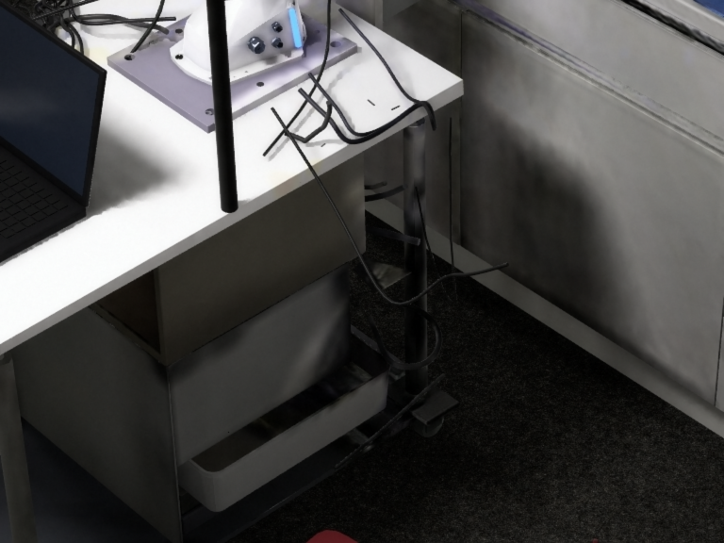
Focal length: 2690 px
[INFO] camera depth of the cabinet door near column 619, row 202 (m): 4.47
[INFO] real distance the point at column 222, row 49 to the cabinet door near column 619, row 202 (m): 0.95
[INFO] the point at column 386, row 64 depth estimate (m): 4.15
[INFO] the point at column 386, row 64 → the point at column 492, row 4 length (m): 0.38
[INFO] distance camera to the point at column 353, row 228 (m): 4.30
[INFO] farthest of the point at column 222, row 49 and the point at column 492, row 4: point at column 492, row 4
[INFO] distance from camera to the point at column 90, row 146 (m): 3.91
